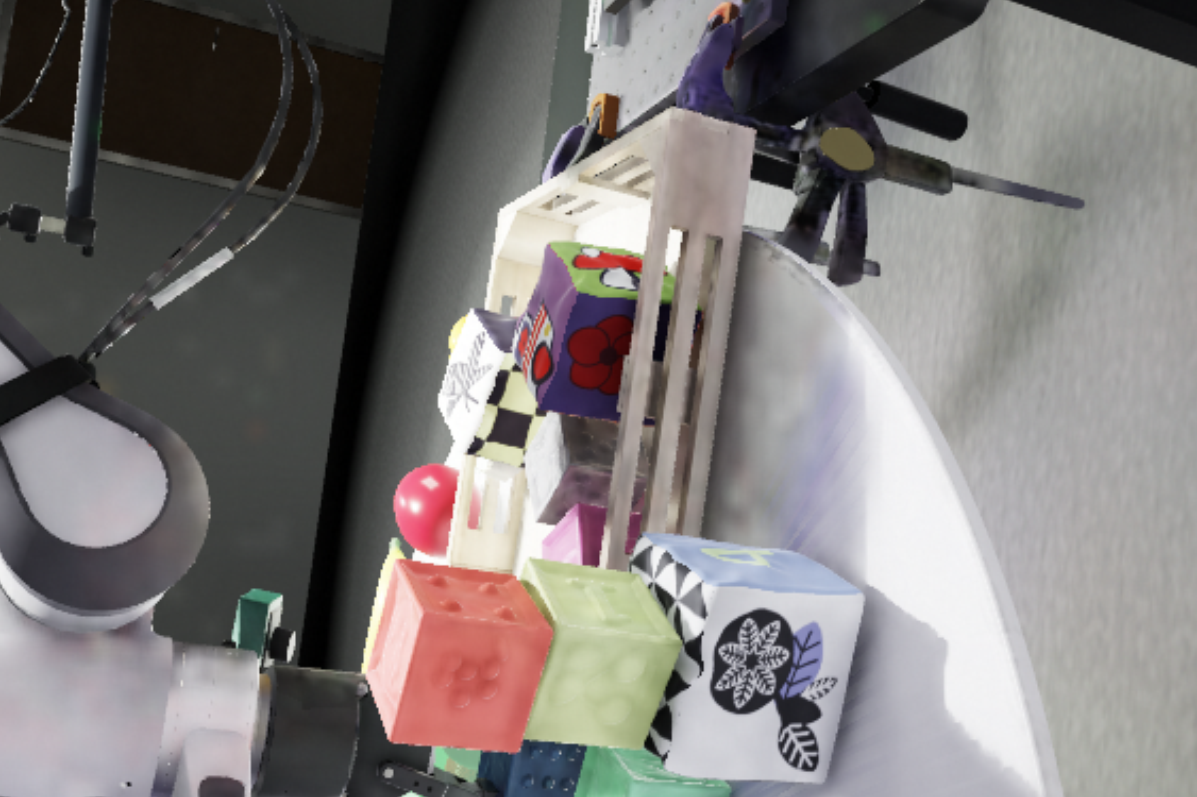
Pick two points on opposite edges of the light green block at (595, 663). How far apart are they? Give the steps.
Actual span ≈ 7.3 cm
Endpoints: (588, 745), (604, 569)
Span in the image = √((604 − 588)² + (745 − 569)²) = 177 px
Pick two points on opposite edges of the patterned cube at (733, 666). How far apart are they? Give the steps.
Actual span ≈ 9.8 cm
Endpoints: (718, 779), (751, 546)
Span in the image = √((751 − 718)² + (779 − 546)²) = 235 px
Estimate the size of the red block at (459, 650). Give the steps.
Actual span ≈ 7.5 cm
Endpoints: (445, 747), (471, 569)
Span in the image = √((471 − 445)² + (747 − 569)²) = 180 px
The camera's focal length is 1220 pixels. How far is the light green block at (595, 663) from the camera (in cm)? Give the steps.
Depth = focal length × actual span ÷ span in the image = 1220 × 7.3 ÷ 177 = 50.3 cm
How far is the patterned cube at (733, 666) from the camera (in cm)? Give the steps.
Depth = focal length × actual span ÷ span in the image = 1220 × 9.8 ÷ 235 = 50.9 cm
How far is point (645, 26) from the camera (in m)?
0.984
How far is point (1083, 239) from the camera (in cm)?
186.1
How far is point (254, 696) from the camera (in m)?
0.645
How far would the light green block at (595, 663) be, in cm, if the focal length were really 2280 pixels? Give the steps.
Depth = focal length × actual span ÷ span in the image = 2280 × 7.3 ÷ 177 = 94.0 cm
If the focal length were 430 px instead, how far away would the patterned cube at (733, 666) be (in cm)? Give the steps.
Depth = focal length × actual span ÷ span in the image = 430 × 9.8 ÷ 235 = 17.9 cm
